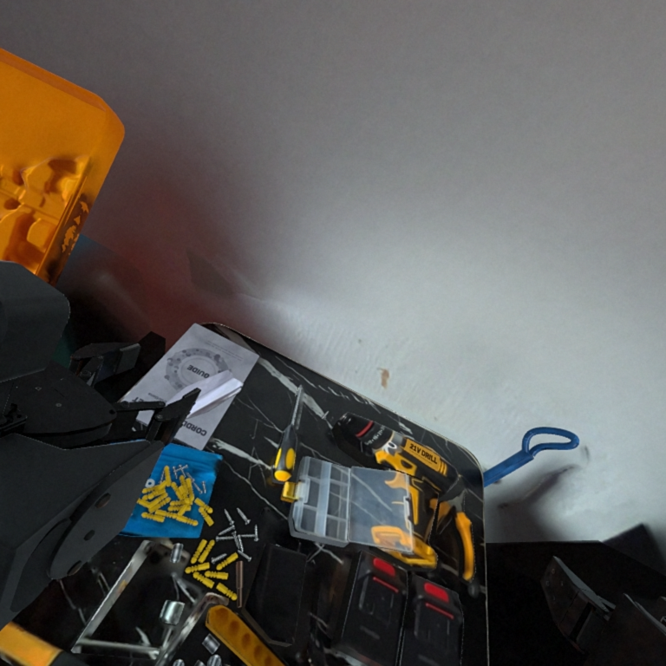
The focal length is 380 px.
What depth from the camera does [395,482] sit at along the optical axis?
0.506 m

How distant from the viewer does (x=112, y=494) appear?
212 mm

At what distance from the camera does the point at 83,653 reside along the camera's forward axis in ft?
1.058

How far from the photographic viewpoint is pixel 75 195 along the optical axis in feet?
1.537

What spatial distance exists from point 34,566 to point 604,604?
1.215 ft

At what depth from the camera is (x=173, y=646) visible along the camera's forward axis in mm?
341

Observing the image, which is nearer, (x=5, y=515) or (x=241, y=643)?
(x=5, y=515)

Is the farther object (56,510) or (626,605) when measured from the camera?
(626,605)

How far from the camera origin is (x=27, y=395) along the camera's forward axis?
0.768 feet

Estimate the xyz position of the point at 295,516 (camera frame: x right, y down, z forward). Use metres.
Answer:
(-0.044, 0.215, 0.442)

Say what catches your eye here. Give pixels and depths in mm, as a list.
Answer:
- orange bit holder (252, 649): 349 mm
- cordless drill (408, 460): 519 mm
- black charger (272, 607): 370 mm
- black battery pack (377, 620): 388 mm
- clear plastic organizer box (324, 499): 467 mm
- instruction manual (214, 353): 581 mm

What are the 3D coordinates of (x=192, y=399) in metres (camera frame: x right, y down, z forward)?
(-0.125, 0.059, 0.334)

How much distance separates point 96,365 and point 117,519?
0.124m

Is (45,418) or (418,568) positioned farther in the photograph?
(418,568)

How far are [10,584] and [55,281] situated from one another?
439mm

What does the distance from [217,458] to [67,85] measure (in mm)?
497

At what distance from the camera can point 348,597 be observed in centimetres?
40.5

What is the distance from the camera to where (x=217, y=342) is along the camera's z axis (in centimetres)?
59.7
